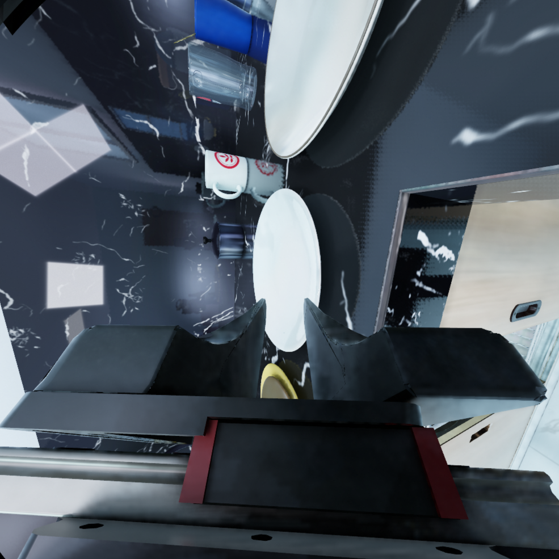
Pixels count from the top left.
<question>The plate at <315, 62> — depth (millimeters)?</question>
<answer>226</answer>
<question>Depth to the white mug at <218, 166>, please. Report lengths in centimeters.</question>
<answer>48.7</answer>
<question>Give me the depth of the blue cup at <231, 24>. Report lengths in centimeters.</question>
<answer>42.6</answer>
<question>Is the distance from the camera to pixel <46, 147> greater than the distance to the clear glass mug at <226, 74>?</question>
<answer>yes</answer>
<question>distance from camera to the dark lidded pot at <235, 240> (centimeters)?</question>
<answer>56.6</answer>
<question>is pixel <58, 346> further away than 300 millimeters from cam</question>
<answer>yes</answer>
